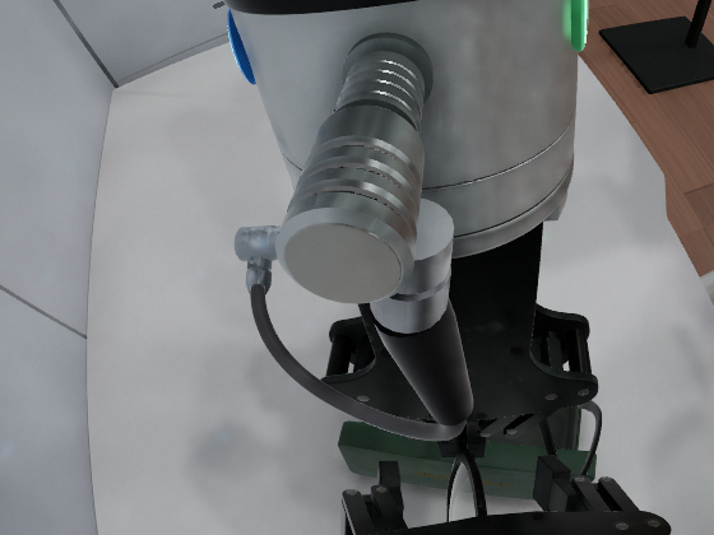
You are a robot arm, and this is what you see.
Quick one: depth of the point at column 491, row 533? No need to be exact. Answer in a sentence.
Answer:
I'd estimate 0.12 m.
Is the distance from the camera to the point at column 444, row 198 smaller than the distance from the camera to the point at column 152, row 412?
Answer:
Yep.
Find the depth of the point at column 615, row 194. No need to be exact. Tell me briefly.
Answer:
Approximately 0.41 m.
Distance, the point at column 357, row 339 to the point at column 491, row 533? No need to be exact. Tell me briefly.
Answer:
roughly 0.08 m
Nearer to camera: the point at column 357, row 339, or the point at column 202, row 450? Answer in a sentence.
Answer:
The nearer one is the point at column 357, row 339.
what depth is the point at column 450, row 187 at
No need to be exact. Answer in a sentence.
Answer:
It's about 0.07 m away.
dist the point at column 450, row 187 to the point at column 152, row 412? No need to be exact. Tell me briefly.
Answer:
Approximately 0.42 m.
